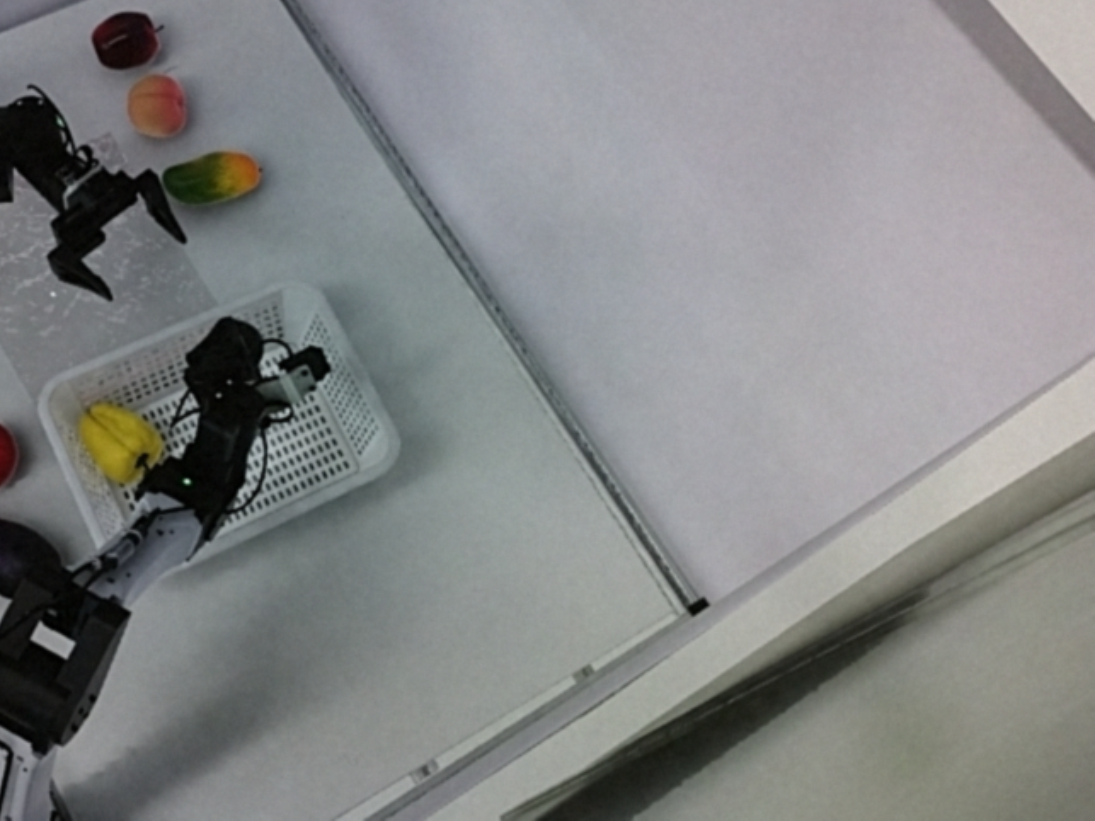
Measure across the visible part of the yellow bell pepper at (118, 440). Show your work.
Real size ≈ 7.1 cm
Opposite edges: (96, 463), (141, 418)
Size in the image = √((141 − 96)² + (463 − 418)²) = 64 px
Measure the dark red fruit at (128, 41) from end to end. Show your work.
Real size ≈ 8.4 cm
Opposite edges: (92, 41), (157, 41)
Size in the image = 157 − 92 = 65 px
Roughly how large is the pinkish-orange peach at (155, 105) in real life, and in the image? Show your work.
Real size ≈ 7.7 cm
Opposite edges: (155, 74), (155, 135)
Size in the image = 135 − 74 = 61 px
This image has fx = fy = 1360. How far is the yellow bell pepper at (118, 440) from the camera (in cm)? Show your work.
Distance from the camera = focal length × real size / size in the image = 1360 × 7.1 / 64 = 150.9 cm
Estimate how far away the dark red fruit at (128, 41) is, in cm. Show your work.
Distance from the camera = focal length × real size / size in the image = 1360 × 8.4 / 65 = 175.8 cm
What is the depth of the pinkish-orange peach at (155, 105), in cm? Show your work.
Distance from the camera = focal length × real size / size in the image = 1360 × 7.7 / 61 = 171.7 cm
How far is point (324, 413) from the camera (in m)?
1.650
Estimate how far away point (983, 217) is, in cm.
88.8
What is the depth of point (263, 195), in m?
1.767
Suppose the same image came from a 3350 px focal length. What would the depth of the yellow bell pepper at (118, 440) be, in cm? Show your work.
Distance from the camera = focal length × real size / size in the image = 3350 × 7.1 / 64 = 371.6 cm
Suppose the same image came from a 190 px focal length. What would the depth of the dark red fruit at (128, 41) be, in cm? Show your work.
Distance from the camera = focal length × real size / size in the image = 190 × 8.4 / 65 = 24.6 cm
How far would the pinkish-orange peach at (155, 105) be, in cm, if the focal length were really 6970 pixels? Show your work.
Distance from the camera = focal length × real size / size in the image = 6970 × 7.7 / 61 = 879.8 cm
